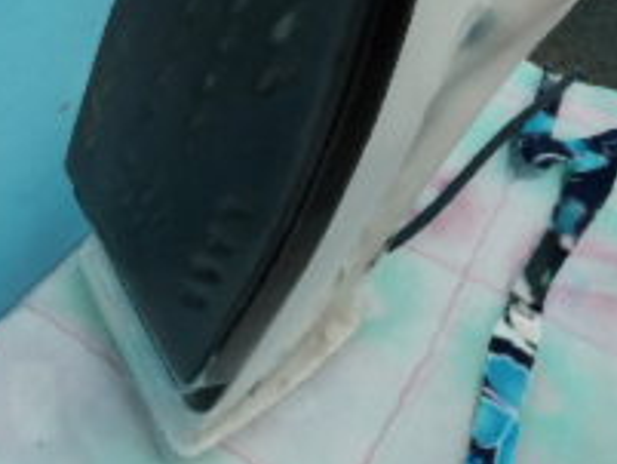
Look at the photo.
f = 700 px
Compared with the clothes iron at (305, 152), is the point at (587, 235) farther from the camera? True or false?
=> true
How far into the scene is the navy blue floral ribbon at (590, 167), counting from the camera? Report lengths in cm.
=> 46.1
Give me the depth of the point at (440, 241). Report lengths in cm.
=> 40.3
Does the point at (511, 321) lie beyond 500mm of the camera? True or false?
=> false
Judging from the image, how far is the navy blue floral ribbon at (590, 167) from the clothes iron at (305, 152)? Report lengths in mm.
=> 316
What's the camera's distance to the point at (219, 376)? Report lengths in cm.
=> 24.7
